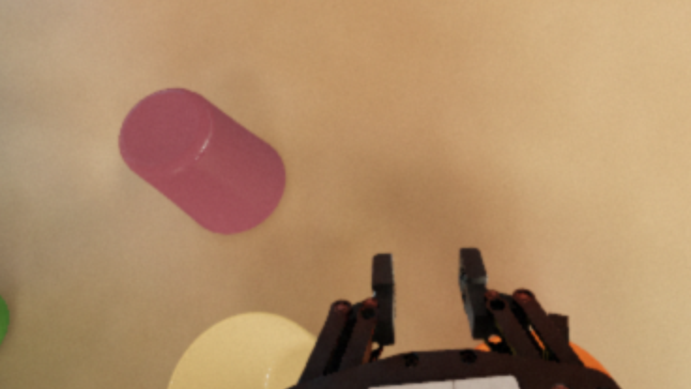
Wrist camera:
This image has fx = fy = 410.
> Depth of the spot at column 549, row 371 from the viewer?
A. 10.0cm
B. 4.7cm
A.
> Need the farther of the purple plastic cup at column 190, row 130 and the spot at column 462, row 357 from the camera.
A. the purple plastic cup at column 190, row 130
B. the spot at column 462, row 357
A.
> Give the depth of the spot at column 316, row 369 relative to the camera.
A. 41.3cm
B. 22.0cm
C. 11.7cm
C.
> Report the depth value at the spot at column 564, row 378.
A. 9.7cm
B. 2.1cm
C. 4.5cm
A.
> Tell me the distance from the viewpoint to the spot at column 410, row 386.
A. 10.3cm
B. 14.5cm
A.
> Need depth of the spot at column 470, row 301 from the camera.
A. 13.5cm
B. 24.7cm
A.
> Need depth of the spot at column 477, row 260 from the camera.
A. 7.5cm
B. 58.4cm
C. 29.4cm
D. 14.8cm
D.
